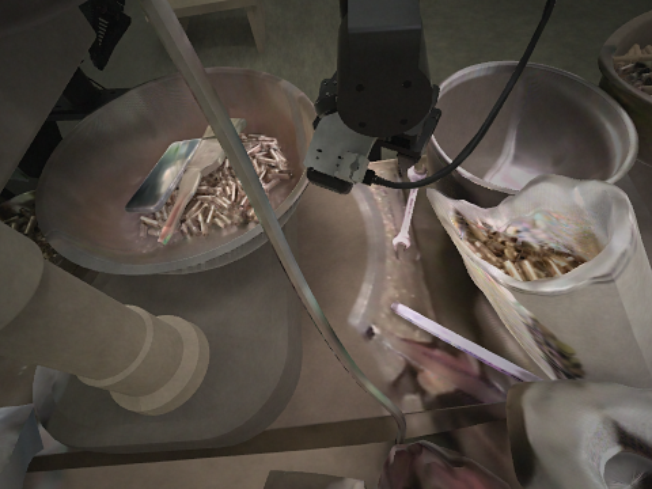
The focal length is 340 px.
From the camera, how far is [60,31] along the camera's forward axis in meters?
0.270

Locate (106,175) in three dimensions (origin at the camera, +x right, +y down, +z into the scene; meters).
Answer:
(-0.328, -0.103, 0.528)

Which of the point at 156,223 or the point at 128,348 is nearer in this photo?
the point at 128,348

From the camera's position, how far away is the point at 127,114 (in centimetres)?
54.2

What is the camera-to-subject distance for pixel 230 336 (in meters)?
0.400

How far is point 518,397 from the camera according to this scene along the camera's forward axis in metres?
0.296

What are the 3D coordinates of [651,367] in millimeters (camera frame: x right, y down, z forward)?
(288, 109, 286)

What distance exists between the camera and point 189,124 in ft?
1.913

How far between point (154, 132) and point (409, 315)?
49.6 centimetres

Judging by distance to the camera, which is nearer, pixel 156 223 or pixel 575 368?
pixel 575 368

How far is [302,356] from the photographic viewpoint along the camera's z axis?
0.428 metres

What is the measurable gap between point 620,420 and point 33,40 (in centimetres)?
51.8

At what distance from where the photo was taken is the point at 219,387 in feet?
1.219

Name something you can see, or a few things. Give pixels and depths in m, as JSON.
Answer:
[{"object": "open-ended wrench", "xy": [405, 224], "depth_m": 0.501}, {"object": "small grey bag", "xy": [7, 439], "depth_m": 0.353}, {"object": "tablet", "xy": [163, 181], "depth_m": 0.505}]

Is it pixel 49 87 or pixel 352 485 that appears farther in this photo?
pixel 352 485

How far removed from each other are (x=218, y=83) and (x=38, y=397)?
47.4cm

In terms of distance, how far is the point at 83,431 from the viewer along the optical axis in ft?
1.200

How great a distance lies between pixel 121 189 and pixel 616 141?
2.227 feet
